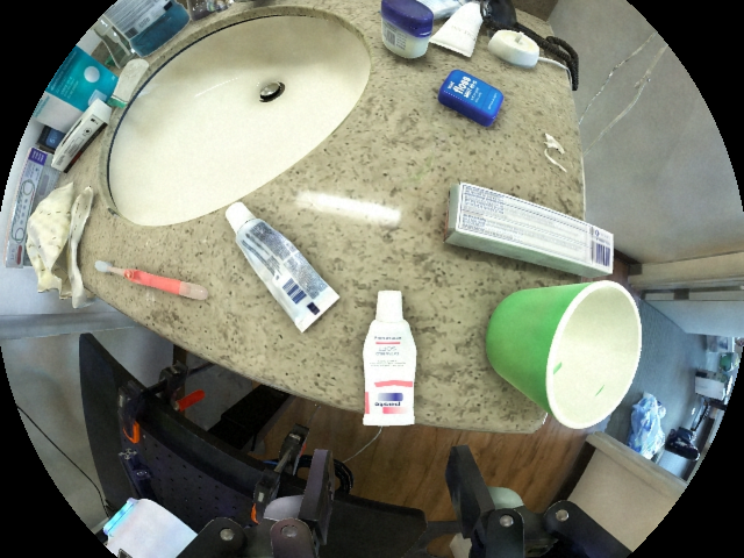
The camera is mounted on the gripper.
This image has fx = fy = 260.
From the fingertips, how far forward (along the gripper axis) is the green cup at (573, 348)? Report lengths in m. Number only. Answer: 0.052
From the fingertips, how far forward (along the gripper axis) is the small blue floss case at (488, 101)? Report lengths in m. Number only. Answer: 0.100
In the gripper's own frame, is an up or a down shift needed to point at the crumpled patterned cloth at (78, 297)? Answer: up
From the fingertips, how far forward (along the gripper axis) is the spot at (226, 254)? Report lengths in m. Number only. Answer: 0.099
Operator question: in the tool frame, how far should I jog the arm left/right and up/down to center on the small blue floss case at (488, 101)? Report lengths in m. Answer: 0.090 to the right and 0.219 up
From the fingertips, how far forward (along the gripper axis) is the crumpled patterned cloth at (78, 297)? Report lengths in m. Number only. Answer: 0.082
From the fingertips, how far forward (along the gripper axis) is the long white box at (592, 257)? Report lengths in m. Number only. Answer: 0.061
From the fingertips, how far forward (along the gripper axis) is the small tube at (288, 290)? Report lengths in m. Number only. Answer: 0.084
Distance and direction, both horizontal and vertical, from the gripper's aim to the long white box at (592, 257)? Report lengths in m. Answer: 0.156 to the right and 0.090 up
